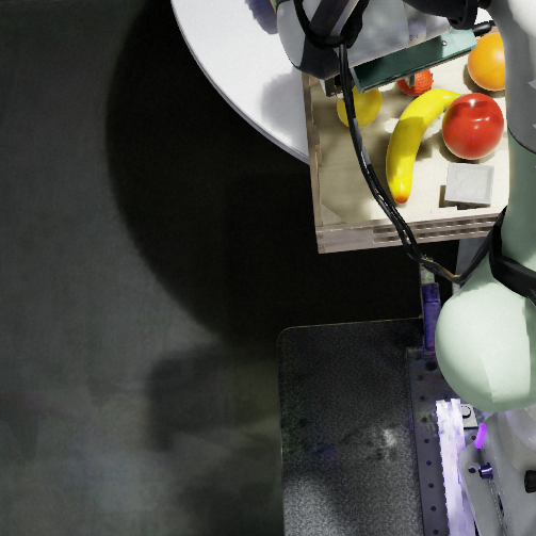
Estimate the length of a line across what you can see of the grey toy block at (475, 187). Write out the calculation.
Actual size ≈ 5.4 cm
Endpoints: (445, 185), (492, 189)
Apparent size = √((492 - 445)² + (189 - 185)²) = 47 px
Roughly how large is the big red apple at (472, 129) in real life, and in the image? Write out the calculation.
Actual size ≈ 8.1 cm
Endpoints: (472, 92), (472, 159)
Apparent size = 159 - 92 = 67 px
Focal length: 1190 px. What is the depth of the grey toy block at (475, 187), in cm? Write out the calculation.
Distance from the camera = focal length · actual size / apparent size = 1190 · 5.4 / 47 = 136.7 cm
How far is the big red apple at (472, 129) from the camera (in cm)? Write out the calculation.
Distance from the camera = focal length · actual size / apparent size = 1190 · 8.1 / 67 = 143.9 cm
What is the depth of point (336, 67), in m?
1.145
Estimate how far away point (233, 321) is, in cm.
225.6
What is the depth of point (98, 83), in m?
2.573
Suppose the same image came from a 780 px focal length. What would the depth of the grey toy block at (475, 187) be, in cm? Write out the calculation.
Distance from the camera = focal length · actual size / apparent size = 780 · 5.4 / 47 = 89.6 cm
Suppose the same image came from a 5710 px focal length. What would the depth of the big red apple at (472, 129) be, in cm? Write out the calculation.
Distance from the camera = focal length · actual size / apparent size = 5710 · 8.1 / 67 = 690.3 cm
